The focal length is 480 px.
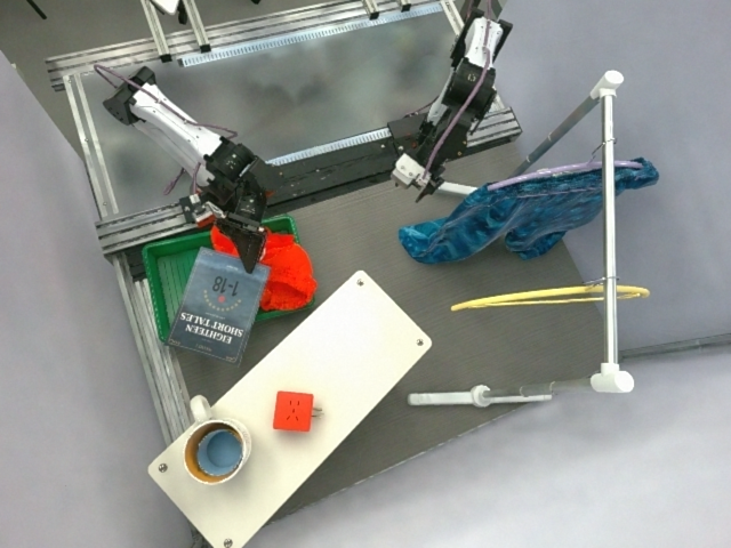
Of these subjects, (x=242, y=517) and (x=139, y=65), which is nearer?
(x=242, y=517)

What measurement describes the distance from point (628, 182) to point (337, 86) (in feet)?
2.78

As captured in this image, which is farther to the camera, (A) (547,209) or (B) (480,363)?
(B) (480,363)

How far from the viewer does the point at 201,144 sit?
965 mm

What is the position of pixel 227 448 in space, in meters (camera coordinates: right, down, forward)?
(-0.228, 0.289, 0.797)

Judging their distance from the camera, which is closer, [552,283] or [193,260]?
[193,260]

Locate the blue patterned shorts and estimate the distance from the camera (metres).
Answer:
(489, 215), 1.089 metres

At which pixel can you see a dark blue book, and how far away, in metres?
(214, 303), 0.966 metres

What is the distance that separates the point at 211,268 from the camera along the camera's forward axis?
0.97m

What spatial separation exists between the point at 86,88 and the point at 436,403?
1.26 meters

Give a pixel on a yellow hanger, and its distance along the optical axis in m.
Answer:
(540, 293), 0.843 m

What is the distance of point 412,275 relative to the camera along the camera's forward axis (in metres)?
1.31

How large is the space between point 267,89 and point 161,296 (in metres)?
0.66

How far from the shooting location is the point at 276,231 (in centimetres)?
128.4

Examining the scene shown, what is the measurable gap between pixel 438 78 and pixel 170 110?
872mm

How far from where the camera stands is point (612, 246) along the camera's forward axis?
788 mm

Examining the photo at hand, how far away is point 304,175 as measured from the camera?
134.0 centimetres

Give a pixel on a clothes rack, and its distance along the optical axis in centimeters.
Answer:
(610, 368), 73.2 centimeters

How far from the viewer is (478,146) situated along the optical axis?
1471 millimetres

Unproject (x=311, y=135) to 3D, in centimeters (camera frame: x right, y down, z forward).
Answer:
(-15.5, -39.7, 137.8)

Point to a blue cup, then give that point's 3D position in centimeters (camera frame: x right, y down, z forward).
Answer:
(227,449), at (-22.8, 29.0, 79.6)

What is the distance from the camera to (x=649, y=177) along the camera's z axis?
39.39 inches

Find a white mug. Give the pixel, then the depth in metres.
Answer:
(190, 444), 0.716 metres
